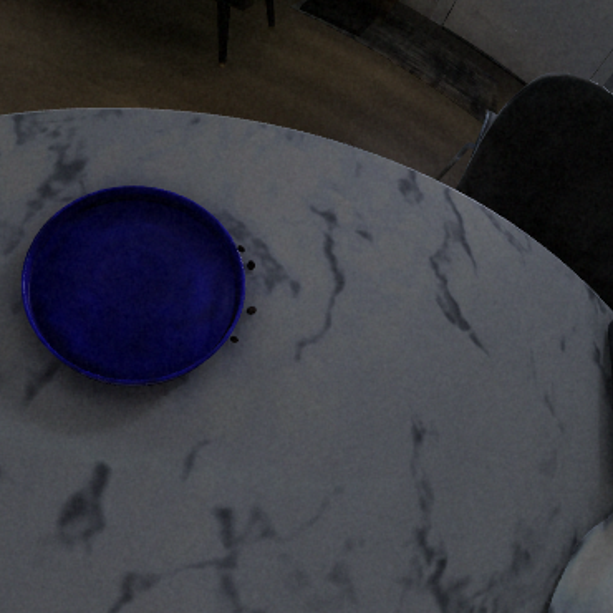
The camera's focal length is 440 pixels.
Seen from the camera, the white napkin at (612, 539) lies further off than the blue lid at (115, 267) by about 3.7 cm.
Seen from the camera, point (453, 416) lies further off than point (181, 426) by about 4.3 cm.
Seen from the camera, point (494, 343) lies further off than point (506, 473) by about 2.9 cm.
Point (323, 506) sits 15.3 cm from the camera.
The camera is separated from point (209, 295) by 16.8 cm.
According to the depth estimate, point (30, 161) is 16.9 cm from the camera.
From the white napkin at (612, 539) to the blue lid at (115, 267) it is 30.2 cm.
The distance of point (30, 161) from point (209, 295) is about 10.9 cm.
